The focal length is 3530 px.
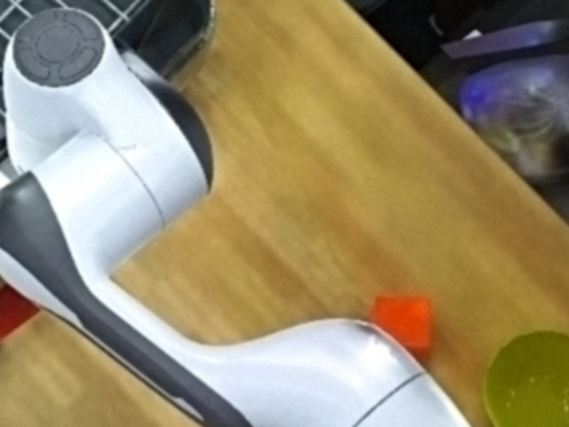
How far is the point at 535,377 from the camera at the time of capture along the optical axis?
3333 millimetres

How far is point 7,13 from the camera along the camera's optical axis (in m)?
3.350

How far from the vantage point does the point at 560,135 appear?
358.3cm

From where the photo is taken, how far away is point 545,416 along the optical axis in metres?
3.323

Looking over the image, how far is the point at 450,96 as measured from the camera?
3625 millimetres

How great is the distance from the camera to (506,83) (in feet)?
11.807

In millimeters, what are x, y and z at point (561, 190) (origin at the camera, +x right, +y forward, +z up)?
(283, 3604, 24)

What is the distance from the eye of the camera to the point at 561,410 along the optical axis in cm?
332.6

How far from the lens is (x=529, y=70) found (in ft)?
11.839
